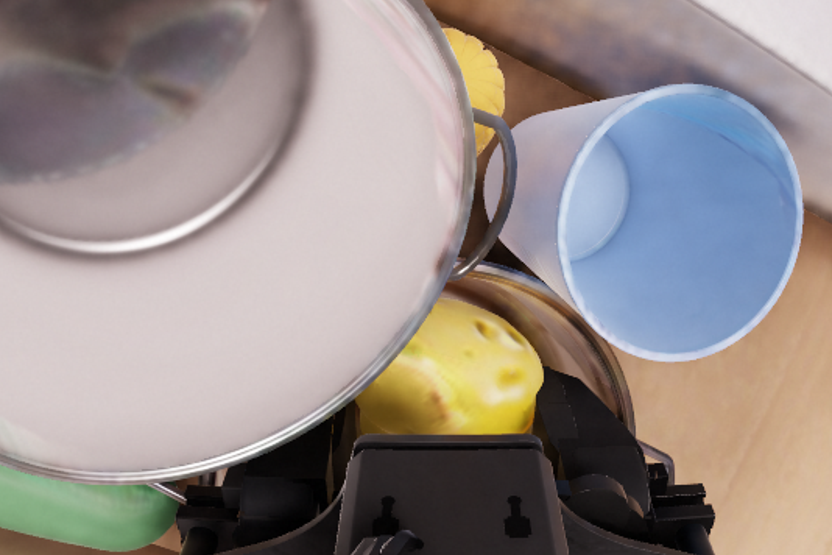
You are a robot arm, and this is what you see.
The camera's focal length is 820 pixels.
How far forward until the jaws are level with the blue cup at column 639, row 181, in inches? 1.1 in
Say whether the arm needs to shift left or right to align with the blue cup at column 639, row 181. right
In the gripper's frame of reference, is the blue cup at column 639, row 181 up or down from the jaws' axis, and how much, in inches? 1.8 in up
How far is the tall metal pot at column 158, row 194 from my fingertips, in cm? 8.0 cm
